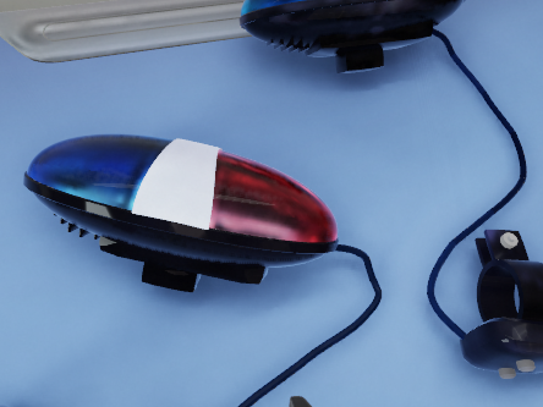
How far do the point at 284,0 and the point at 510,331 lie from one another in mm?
152

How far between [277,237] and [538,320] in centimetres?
9.9

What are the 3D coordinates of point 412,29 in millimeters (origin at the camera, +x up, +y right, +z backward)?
(79, 64, -209)

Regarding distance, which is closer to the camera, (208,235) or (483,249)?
(208,235)

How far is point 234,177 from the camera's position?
0.144 metres

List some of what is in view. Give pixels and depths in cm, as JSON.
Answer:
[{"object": "cable", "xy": [451, 242], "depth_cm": 19.5}]

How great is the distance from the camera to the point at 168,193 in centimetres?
13.7

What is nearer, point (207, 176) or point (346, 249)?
point (207, 176)

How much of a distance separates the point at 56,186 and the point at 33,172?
13 millimetres

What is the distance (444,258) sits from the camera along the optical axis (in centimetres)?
19.1

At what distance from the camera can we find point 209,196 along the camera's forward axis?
0.138 meters

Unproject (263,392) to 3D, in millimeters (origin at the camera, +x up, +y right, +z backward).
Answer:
(-66, -3, -160)

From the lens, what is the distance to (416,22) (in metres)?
0.207

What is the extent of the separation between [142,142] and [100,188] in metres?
0.021

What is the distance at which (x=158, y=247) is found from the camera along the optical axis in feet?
0.473

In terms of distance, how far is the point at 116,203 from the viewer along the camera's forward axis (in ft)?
0.450

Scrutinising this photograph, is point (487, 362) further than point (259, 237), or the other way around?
point (487, 362)

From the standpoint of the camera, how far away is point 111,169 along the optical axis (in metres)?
0.140
